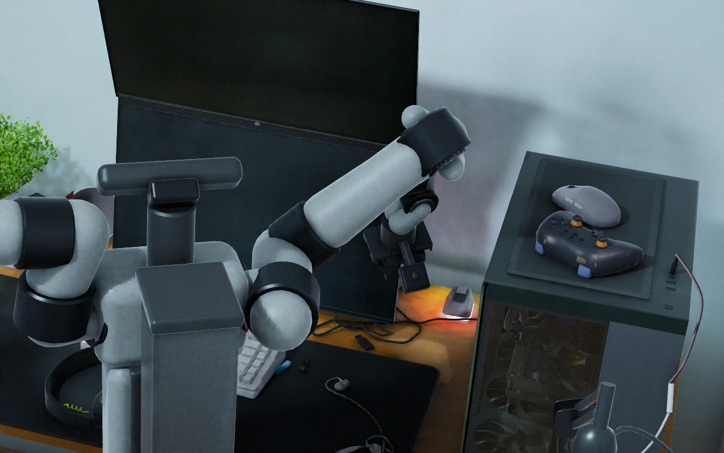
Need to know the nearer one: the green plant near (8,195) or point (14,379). point (14,379)
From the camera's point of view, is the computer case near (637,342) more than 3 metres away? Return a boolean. false
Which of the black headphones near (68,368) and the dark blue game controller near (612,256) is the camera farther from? the black headphones
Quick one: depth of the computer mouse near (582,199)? 2.17 metres
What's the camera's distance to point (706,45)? 2.43 metres
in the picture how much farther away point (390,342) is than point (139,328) 0.69 metres
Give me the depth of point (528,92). 2.56 metres
